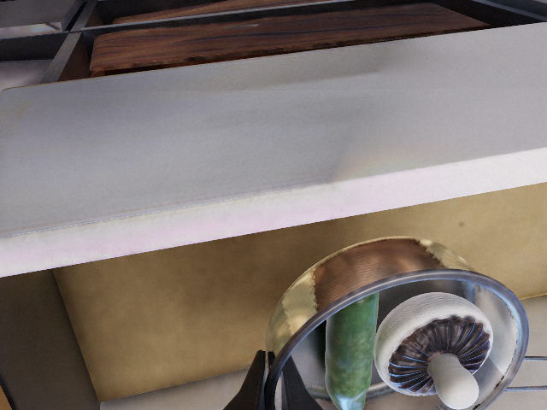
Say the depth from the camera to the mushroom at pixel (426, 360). 184 millimeters
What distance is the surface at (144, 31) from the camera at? 423 millimeters
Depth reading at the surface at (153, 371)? 278 millimeters
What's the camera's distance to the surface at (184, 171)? 160 millimeters
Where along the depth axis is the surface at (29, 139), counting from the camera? 190 millimeters
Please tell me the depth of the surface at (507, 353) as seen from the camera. 193 millimeters
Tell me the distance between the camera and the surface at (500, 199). 274 millimeters
